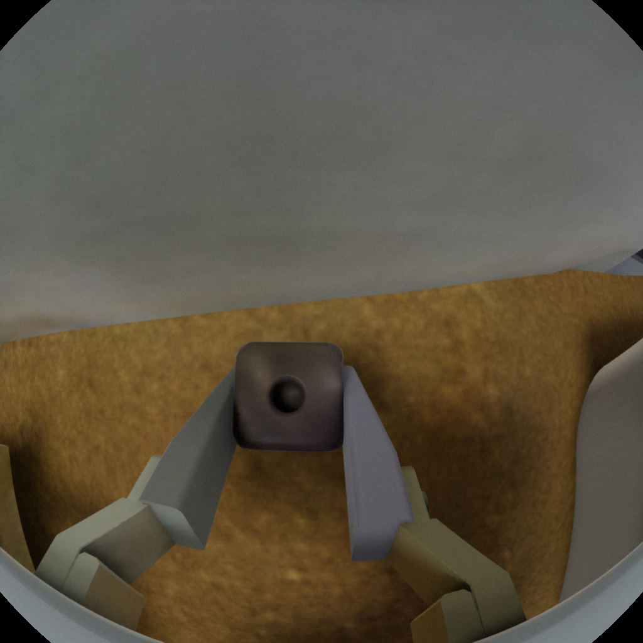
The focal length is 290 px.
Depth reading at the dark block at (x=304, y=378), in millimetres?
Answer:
88 millimetres
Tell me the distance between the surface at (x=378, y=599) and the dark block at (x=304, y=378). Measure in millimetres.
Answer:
189 millimetres
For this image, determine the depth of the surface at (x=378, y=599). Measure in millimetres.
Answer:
134 millimetres
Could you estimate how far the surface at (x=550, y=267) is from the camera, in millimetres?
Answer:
182 millimetres
